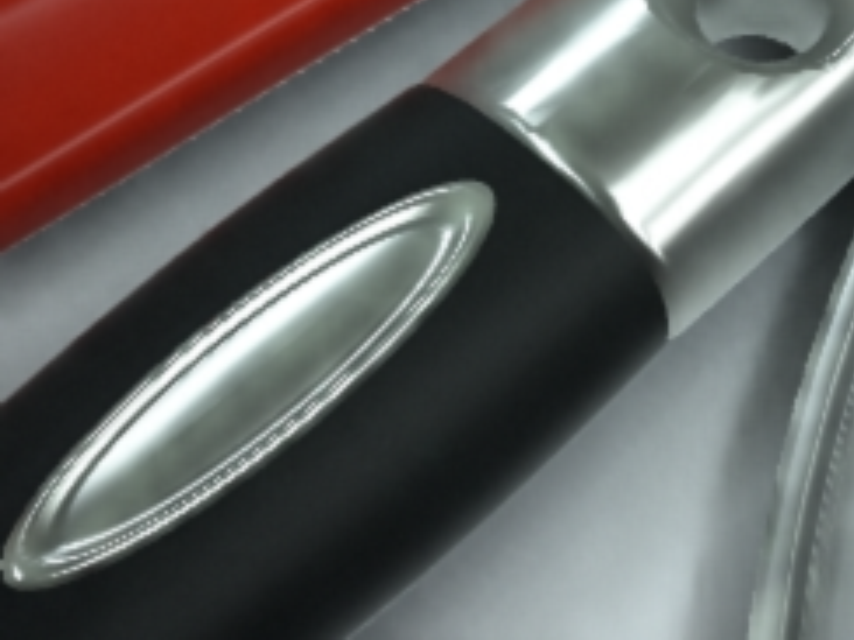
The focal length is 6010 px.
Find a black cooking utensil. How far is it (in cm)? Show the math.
Pixel: (330, 473)
Edge pixels: (341, 133), (586, 426)
Apparent size = √((586 − 341)² + (426 − 133)²) = 382 px
Real size ≈ 2.6 cm
Depth = focal length × real size / apparent size = 6010 × 2.6 / 382 = 40.9 cm
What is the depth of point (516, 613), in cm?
40.9
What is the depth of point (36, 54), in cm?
42.0
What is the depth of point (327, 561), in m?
0.389
